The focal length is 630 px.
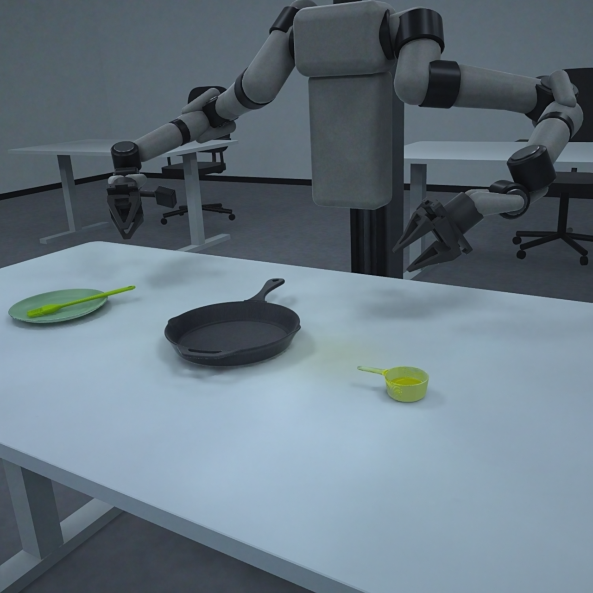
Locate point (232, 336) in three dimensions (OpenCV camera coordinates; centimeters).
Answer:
(-10.6, 6.6, 105.3)

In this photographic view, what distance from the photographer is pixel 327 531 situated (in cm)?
59.5

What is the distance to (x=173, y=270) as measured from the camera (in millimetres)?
1461

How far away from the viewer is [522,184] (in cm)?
101.9

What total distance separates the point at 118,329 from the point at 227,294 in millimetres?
240

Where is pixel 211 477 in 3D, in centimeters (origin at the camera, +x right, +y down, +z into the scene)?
(-9.2, 19.6, 68.5)

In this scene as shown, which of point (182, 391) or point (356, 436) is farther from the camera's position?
point (182, 391)

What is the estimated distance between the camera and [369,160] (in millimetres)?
1328

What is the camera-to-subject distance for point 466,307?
113.7cm

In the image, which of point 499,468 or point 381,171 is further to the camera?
point 381,171

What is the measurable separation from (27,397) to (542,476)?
2.215ft

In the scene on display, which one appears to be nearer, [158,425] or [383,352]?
[158,425]

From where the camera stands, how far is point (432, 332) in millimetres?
1038

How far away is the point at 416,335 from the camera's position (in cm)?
103.0

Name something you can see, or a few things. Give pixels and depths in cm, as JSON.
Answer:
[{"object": "black cast iron frying pan", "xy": [190, 333], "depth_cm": 107.3}, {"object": "green silicone basting brush", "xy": [51, 308], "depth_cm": 119.9}]

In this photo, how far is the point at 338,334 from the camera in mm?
1050

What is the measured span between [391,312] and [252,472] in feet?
1.704

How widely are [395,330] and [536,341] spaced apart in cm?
22.0
